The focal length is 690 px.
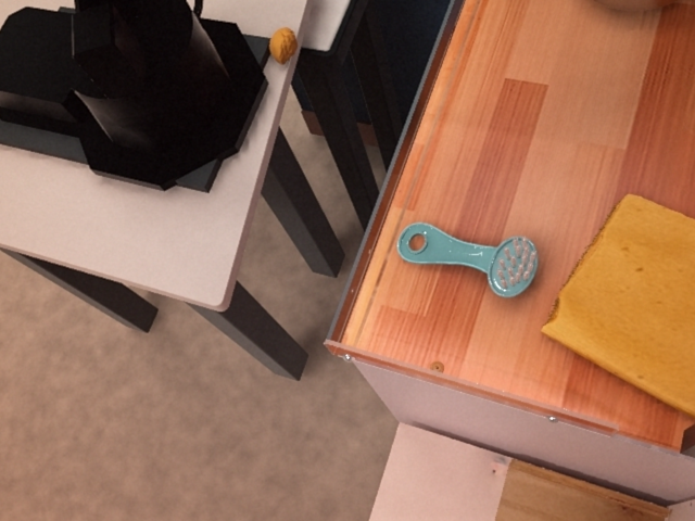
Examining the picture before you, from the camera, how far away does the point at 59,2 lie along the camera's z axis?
0.628 meters

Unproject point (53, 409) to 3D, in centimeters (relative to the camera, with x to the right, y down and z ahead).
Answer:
(-42.5, 21.6, 99.7)

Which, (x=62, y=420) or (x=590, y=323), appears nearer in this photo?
(x=590, y=323)

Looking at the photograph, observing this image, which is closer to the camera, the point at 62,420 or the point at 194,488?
the point at 194,488

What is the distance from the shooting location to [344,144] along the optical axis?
772 millimetres

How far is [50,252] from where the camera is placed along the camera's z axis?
52.4 centimetres

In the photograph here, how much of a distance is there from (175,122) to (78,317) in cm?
64.4

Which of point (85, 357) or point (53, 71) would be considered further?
point (85, 357)

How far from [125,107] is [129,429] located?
61.4 cm

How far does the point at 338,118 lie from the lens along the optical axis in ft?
2.374

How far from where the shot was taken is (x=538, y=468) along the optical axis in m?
0.589

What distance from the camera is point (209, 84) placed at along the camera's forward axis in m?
0.506

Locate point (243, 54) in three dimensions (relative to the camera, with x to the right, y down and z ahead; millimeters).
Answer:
(-82, -162, 544)

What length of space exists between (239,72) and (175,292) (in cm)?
18.0

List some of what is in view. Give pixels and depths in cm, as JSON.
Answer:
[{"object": "yellow cloth", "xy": [669, 268], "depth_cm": 42.9}, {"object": "teal brush", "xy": [505, 266], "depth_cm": 44.4}]

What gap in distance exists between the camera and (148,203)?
1.718ft

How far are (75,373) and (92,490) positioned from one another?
17.2 cm

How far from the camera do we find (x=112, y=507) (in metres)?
0.926
